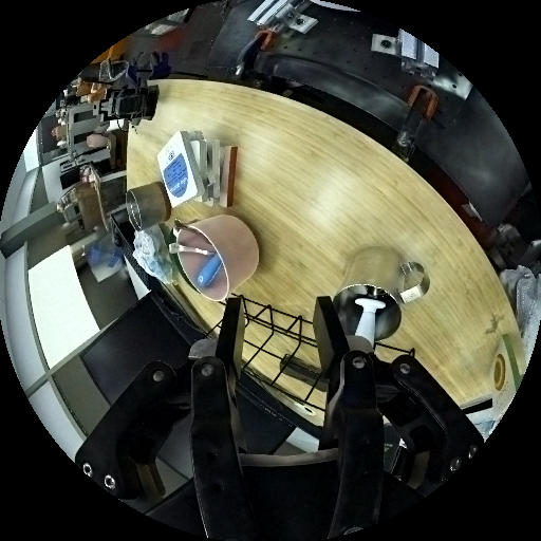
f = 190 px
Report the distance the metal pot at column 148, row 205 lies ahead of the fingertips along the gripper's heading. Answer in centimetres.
30.5cm
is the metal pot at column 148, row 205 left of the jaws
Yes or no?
Yes
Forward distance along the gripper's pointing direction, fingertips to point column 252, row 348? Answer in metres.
0.237m
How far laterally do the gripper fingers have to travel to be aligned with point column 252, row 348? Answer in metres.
0.057m left
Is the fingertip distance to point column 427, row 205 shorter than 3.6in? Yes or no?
No
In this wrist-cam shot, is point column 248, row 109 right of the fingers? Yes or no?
No
